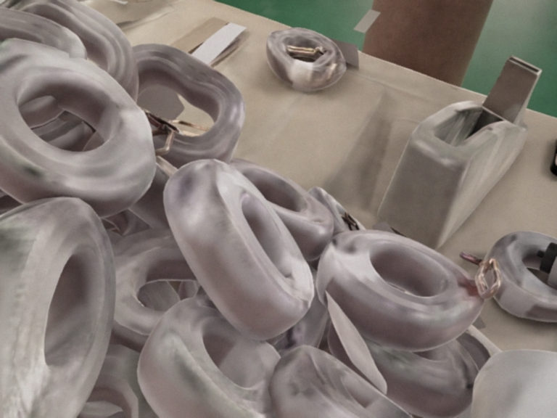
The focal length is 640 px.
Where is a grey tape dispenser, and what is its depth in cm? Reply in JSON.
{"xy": [424, 194], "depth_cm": 55.2}
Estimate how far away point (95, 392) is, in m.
0.293
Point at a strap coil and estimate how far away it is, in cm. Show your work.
Position in the image: (221, 199)
Edges: (183, 165), (290, 327)
Size in the image = sqrt((290 - 183)^2 + (327 - 165)^2) = 194 px
Actual size ≈ 9.4 cm
Depth = focal length * actual size / size in the image = 640 * 9.4 / 194 = 31.0 cm
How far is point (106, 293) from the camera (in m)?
0.289
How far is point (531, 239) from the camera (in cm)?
55.9
